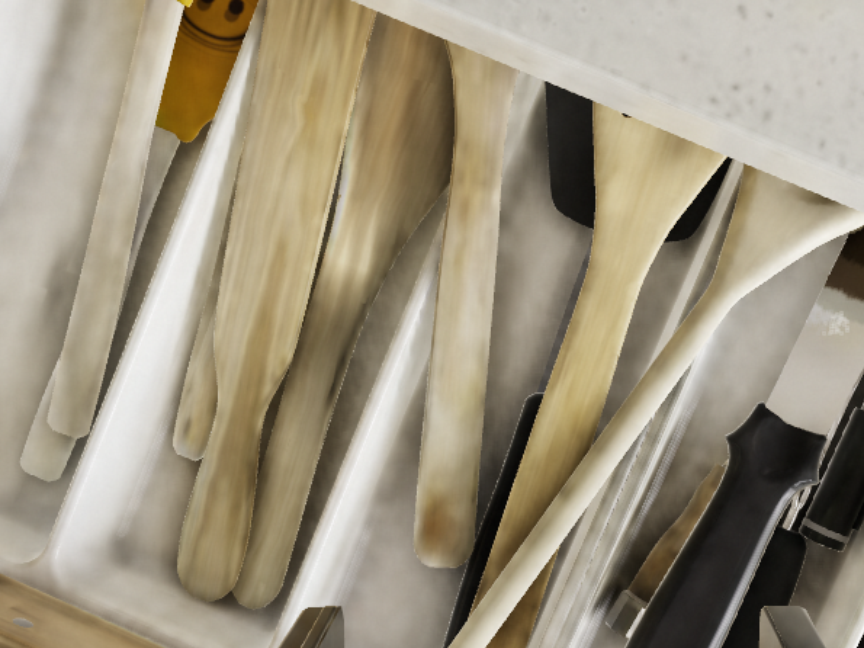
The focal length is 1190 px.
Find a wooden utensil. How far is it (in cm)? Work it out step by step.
Pixel: (265, 288)
Edge pixels: (219, 286), (306, 307)
Apparent size = √((306 − 219)² + (307 − 286)²) = 89 px
Physical size ≈ 3.4 cm
Distance from the camera = focal length × physical size ÷ apparent size = 1190 × 3.4 ÷ 89 = 45.5 cm
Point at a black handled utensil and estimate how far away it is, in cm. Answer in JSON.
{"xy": [796, 404], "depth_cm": 40.6}
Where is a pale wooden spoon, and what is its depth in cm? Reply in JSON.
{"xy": [760, 237], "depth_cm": 40.1}
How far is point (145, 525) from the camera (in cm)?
48.1
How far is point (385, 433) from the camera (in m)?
0.449
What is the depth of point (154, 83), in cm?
43.5
